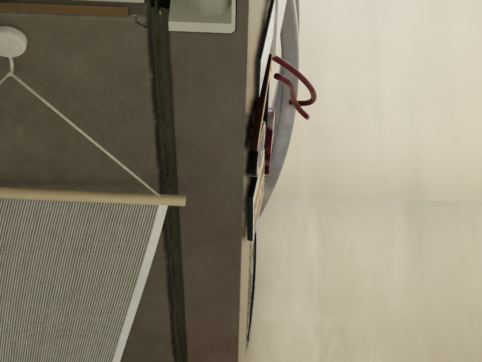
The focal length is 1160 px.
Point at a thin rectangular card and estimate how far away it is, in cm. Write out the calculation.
Pixel: (268, 37)
Endpoints: (256, 89), (275, 2)
Apparent size = √((275 − 256)² + (89 − 2)²) = 89 px
Real size ≈ 8.9 cm
Distance from the camera = focal length × real size ÷ apparent size = 1160 × 8.9 ÷ 89 = 116.0 cm
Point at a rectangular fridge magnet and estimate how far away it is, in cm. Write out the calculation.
Pixel: (253, 211)
Endpoints: (247, 233), (264, 155)
Apparent size = √((264 − 247)² + (233 − 155)²) = 80 px
Real size ≈ 9.0 cm
Distance from the camera = focal length × real size ÷ apparent size = 1160 × 9.0 ÷ 80 = 130.5 cm
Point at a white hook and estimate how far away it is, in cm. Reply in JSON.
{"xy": [13, 41], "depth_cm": 98.1}
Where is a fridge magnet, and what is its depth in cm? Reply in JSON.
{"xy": [289, 66], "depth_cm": 131.3}
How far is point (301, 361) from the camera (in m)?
2.688
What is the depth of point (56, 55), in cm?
100.8
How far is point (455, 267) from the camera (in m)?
2.840
